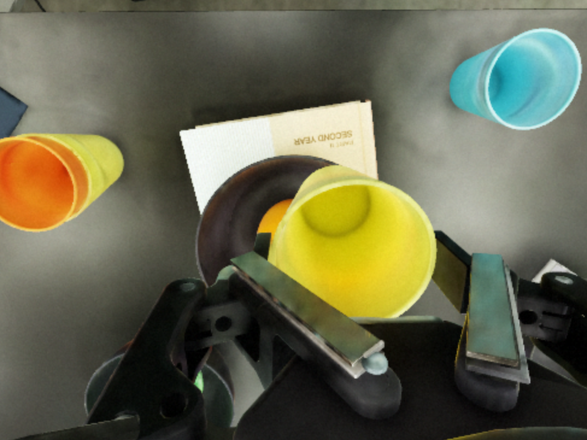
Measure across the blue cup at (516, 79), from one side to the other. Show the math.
Actual size ≈ 7.8 cm
Edges: (500, 44), (539, 126)
Size in pixels = √((539 − 500)² + (126 − 44)²) = 91 px
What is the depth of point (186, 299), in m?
0.099
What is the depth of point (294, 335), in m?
0.082
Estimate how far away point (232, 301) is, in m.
0.107
